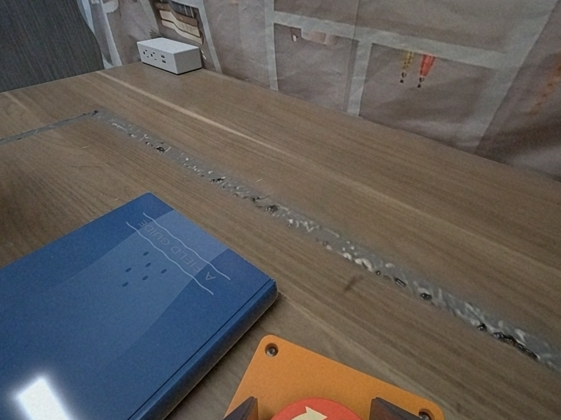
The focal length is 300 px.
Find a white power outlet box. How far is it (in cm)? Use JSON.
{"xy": [167, 49], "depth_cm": 63.6}
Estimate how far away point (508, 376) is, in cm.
19.9
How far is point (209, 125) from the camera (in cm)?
47.1
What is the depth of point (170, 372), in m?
0.17
